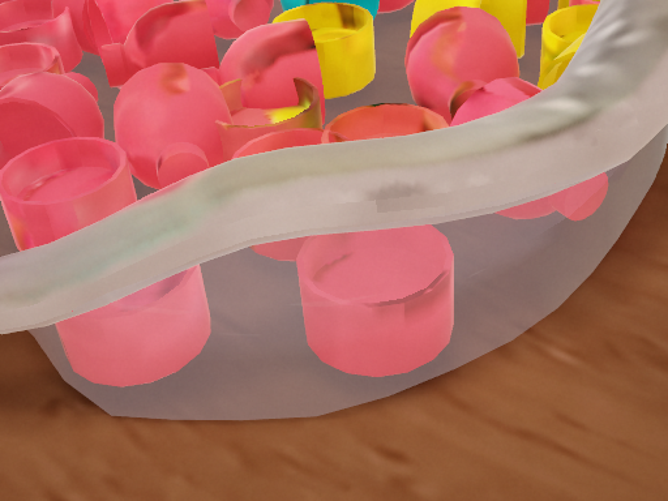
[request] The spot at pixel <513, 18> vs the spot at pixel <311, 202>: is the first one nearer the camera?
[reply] No
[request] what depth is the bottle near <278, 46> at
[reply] Around 226 mm
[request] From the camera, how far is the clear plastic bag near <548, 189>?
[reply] Around 169 mm
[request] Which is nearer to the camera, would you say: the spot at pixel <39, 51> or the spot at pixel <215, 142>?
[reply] The spot at pixel <215, 142>
